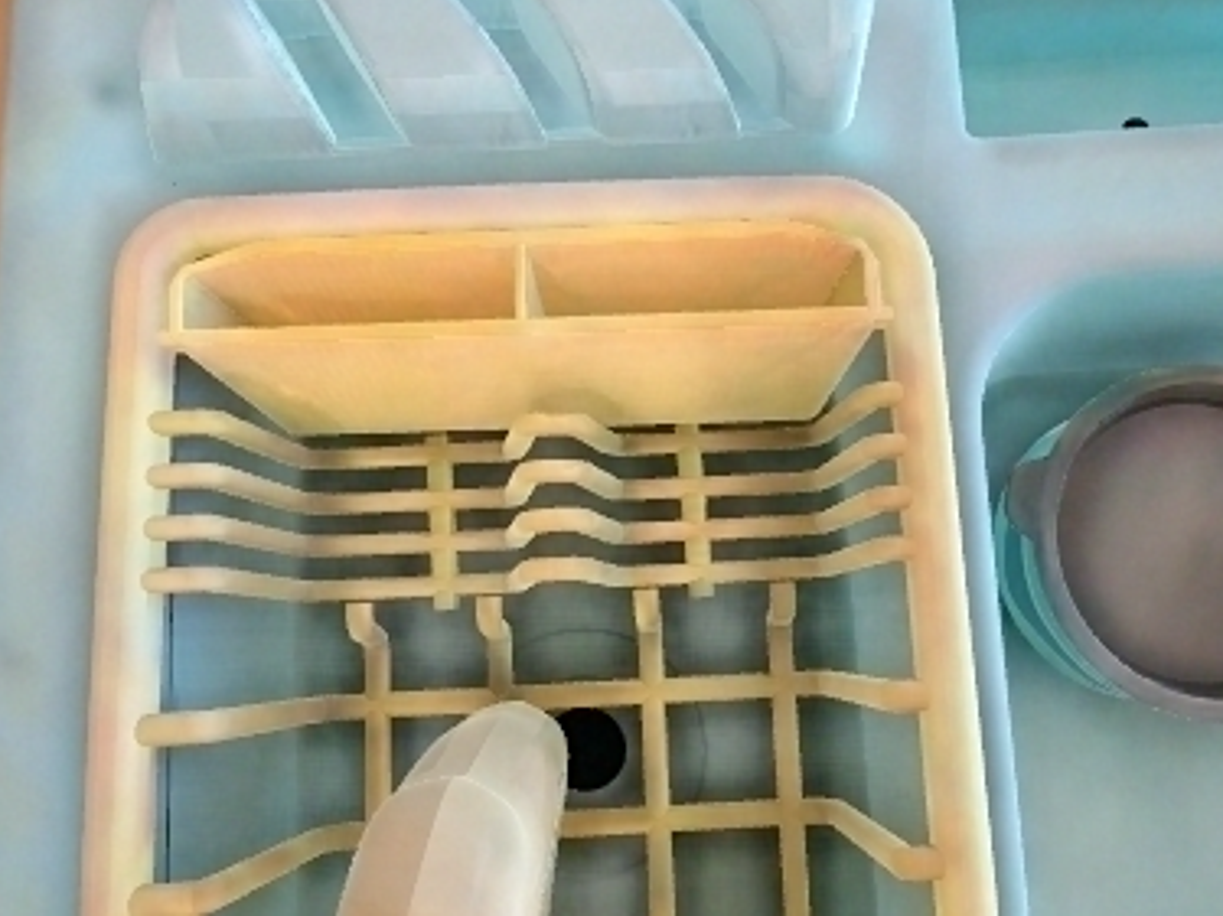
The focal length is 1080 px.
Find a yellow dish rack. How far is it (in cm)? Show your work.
Position in the image: (758, 324)
Edges: (98, 546), (961, 546)
Apparent span = 961 - 98 = 863 px
Real span ≈ 13.0 cm
Depth = focal length · real span / apparent span = 1080 · 13.0 / 863 = 16.3 cm
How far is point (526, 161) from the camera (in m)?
0.182
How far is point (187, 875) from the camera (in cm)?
17.3
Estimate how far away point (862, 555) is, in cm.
17.1
